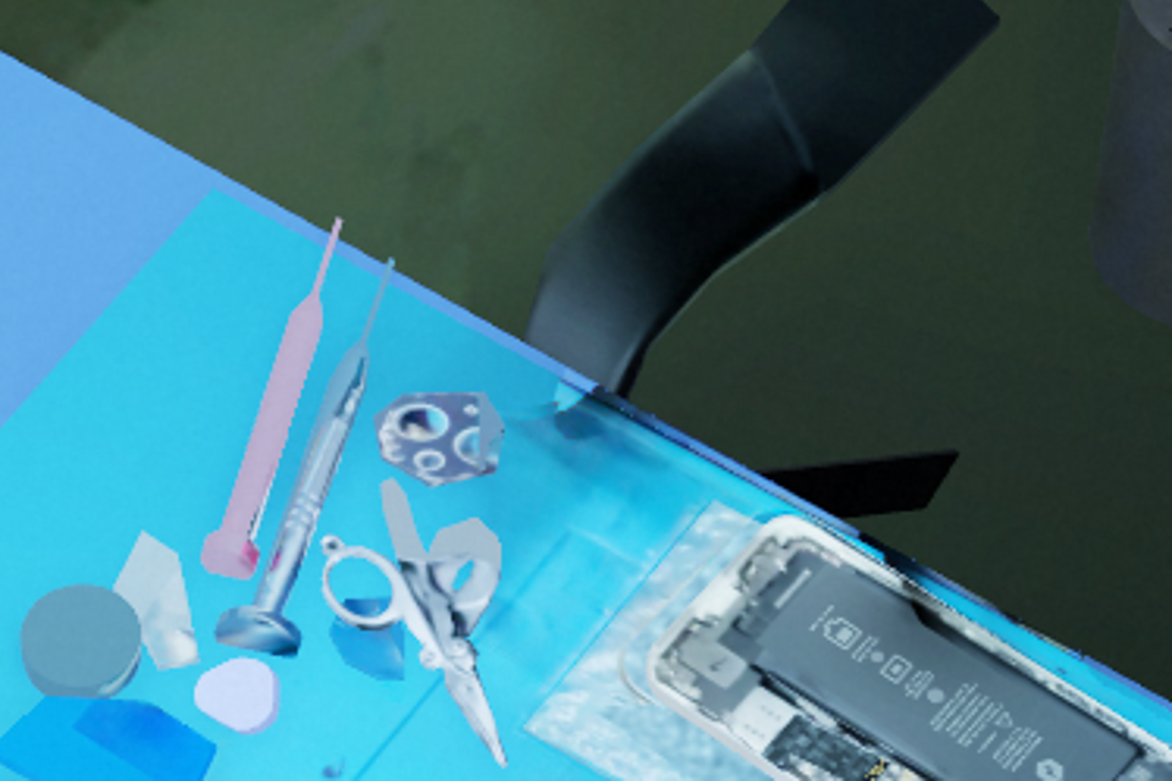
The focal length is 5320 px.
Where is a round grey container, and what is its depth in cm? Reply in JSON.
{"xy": [73, 653], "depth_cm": 148.4}
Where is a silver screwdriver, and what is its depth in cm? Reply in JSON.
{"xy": [267, 632], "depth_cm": 148.2}
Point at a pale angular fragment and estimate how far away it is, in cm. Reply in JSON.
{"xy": [148, 556], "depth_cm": 151.2}
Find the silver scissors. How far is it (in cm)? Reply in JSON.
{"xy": [408, 594], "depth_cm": 149.4}
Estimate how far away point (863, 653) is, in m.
1.47
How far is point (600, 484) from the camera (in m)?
1.52
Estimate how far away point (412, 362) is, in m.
1.55
